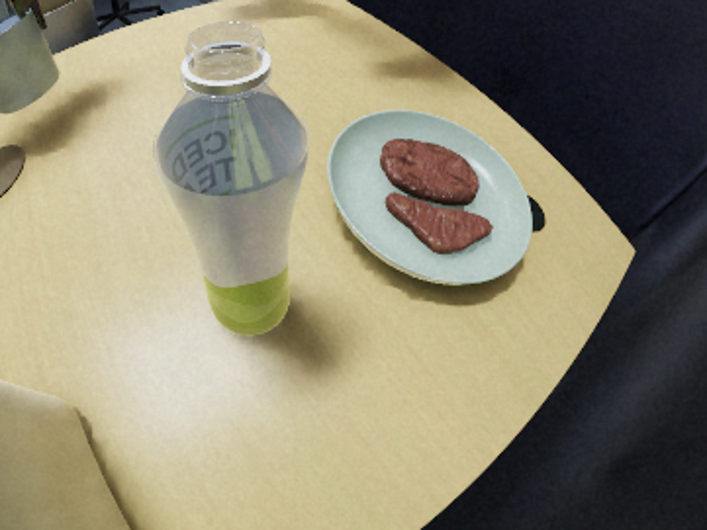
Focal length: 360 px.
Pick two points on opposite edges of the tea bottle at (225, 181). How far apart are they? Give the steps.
Physical size: about 5.6 cm
Endpoints: (172, 202), (309, 150)
Size in the image = sqrt((309 - 172)^2 + (202 - 150)^2) = 147 px
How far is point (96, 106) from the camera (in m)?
0.382
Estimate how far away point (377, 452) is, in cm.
23.1
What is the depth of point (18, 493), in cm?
9.1
